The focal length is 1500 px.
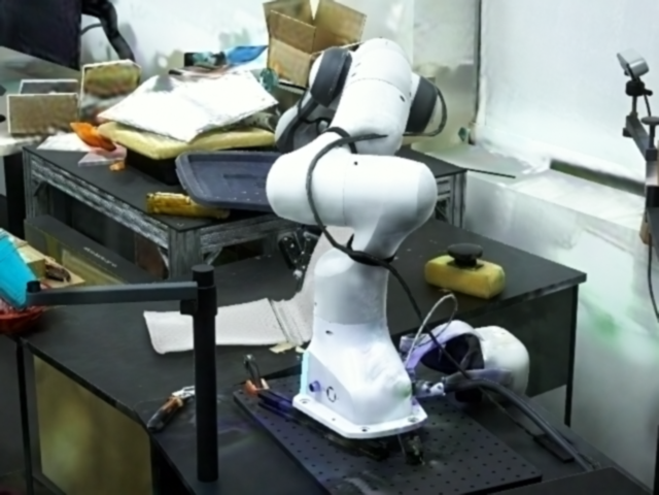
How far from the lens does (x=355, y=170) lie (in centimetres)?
219.4

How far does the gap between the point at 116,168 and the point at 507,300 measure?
97.1 cm

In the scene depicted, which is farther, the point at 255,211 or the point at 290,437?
the point at 255,211

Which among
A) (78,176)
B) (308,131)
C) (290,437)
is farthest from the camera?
(78,176)

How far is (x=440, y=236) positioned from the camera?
324.5cm

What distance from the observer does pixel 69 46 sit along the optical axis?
4.45 metres

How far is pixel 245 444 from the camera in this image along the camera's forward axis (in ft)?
7.48

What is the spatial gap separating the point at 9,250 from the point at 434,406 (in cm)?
83.9

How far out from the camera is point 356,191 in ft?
7.17

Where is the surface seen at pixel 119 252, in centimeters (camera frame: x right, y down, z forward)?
(-64.1, 1.4, 459.7)

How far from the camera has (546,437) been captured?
7.523ft

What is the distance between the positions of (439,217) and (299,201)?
1.35 meters

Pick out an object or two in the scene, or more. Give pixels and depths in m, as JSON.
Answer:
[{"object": "red bowl", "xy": [9, 326], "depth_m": 2.717}, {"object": "yellow block", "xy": [477, 273], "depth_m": 2.892}]

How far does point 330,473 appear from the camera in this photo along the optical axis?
7.103 feet

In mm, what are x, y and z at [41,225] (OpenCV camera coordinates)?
(-675, -52, 3525)

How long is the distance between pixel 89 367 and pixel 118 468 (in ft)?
2.82

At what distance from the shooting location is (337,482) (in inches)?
84.29

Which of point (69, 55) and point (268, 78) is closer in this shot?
point (268, 78)
